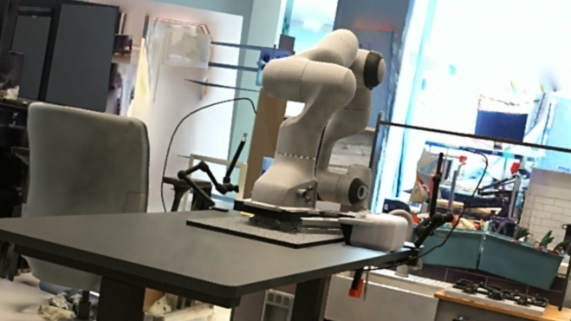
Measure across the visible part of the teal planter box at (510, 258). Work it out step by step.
Real span ≈ 24.0 cm
Endpoints: (482, 250), (557, 272)
Apparent span = √((557 - 482)² + (272 - 250)²) = 78 px
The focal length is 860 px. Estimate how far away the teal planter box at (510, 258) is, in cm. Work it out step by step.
Distance from the camera = focal length · real span / apparent span = 860 · 24.0 / 78 = 264.6 cm
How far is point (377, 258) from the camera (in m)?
2.107
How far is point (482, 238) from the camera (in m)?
2.844
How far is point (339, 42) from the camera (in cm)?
234.8
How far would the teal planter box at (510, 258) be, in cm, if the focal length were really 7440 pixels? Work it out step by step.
Distance from the camera = focal length · real span / apparent span = 7440 · 24.0 / 78 = 2289.2 cm
